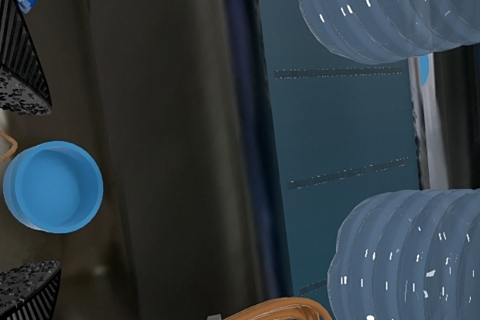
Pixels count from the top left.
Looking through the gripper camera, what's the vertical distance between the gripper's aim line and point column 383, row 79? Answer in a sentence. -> For the arm to point straight at point column 383, row 79, its up/down shift in the gripper's own frame is 44 mm up.
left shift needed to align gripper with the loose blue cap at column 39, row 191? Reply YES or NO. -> YES
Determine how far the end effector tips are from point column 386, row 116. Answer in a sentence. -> Point column 386, row 116 is located 137 mm from the end effector's fingertips.
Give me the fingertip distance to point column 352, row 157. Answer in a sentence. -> Measured at the fingertips, my distance to point column 352, row 157 is 114 mm.
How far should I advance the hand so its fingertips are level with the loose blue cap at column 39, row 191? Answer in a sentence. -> Along the gripper's pointing direction, the loose blue cap at column 39, row 191 lies ahead of the fingertips by 17 mm.
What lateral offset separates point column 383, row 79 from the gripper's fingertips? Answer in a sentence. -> Measured left/right from the fingertips, point column 383, row 79 sits 122 mm right.
